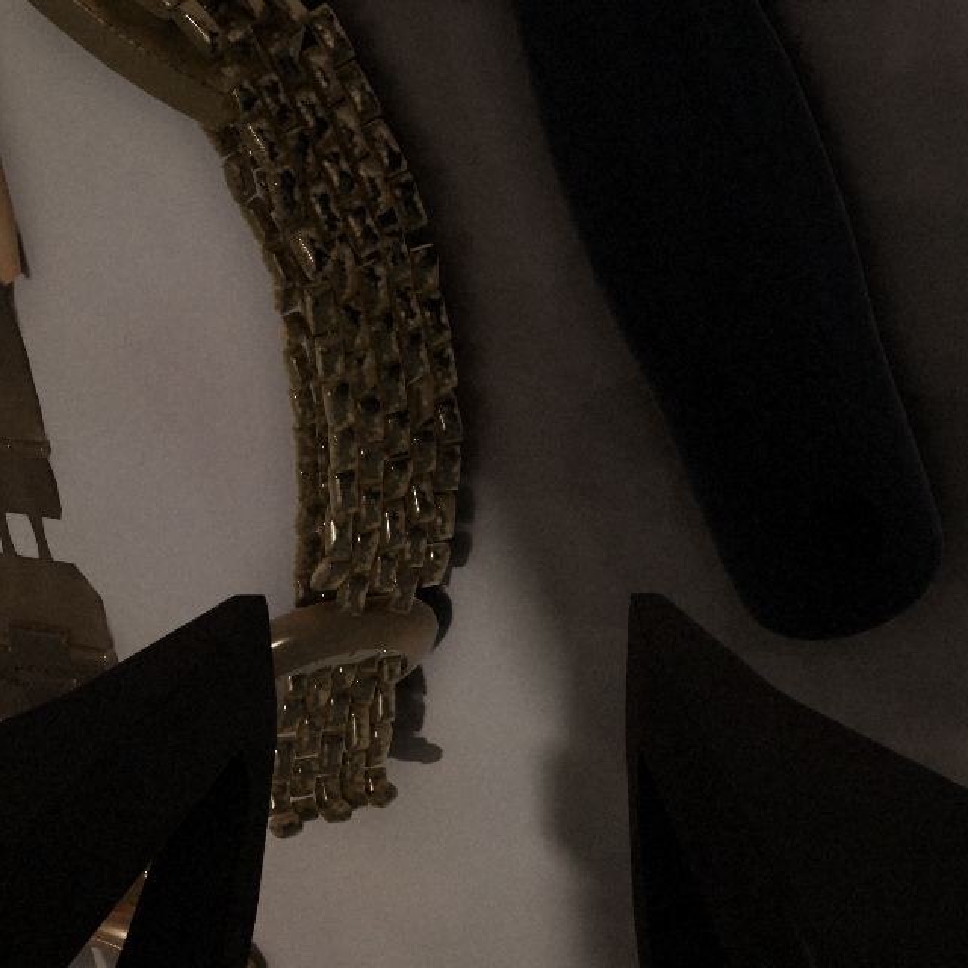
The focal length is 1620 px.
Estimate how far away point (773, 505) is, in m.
0.161
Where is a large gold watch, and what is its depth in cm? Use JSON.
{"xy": [55, 620], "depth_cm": 24.0}
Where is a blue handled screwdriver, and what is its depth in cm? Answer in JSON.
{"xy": [828, 495], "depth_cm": 16.0}
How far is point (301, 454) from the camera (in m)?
0.190
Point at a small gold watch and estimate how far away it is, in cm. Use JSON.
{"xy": [368, 614], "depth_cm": 20.1}
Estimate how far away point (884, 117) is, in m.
0.162
